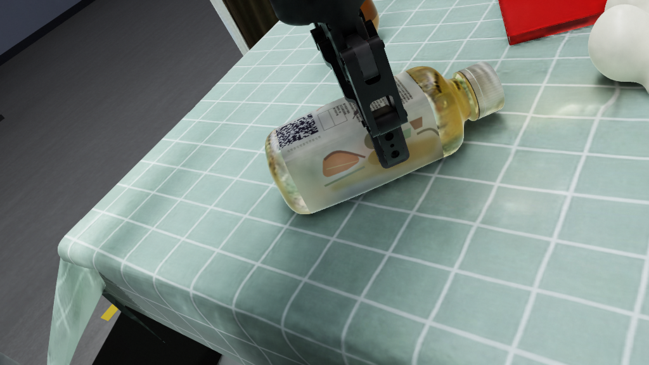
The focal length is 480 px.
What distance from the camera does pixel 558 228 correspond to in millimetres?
293

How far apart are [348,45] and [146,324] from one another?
4.038 ft

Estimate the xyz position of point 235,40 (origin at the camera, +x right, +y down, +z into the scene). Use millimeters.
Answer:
(-190, -304, 1028)

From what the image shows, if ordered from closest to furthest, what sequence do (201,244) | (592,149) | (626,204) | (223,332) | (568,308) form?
(568,308) < (626,204) < (592,149) < (223,332) < (201,244)

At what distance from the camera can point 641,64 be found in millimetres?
334

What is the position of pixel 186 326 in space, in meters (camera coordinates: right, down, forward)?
(-0.126, 0.131, 0.439)

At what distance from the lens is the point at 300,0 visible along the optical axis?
288mm

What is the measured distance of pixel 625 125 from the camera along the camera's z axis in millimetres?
333

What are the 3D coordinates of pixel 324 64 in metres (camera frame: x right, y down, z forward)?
(0.000, -0.140, 0.570)

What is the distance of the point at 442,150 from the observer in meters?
0.368

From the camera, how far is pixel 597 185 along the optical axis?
305 millimetres

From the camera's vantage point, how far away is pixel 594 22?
42.9 cm

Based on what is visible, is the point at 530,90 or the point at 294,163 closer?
the point at 294,163

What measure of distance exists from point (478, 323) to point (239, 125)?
14.02 inches

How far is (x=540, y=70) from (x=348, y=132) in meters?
0.188

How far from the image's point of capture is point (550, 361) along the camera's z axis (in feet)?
0.777

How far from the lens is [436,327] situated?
0.897 feet

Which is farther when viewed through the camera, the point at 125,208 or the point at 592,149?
the point at 125,208

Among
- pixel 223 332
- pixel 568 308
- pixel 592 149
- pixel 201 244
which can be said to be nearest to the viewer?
pixel 568 308

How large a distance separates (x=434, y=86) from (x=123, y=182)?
36.8 cm

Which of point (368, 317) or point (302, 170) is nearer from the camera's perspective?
point (368, 317)

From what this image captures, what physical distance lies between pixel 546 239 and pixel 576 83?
6.32 inches

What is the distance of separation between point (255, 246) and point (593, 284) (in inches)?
9.24
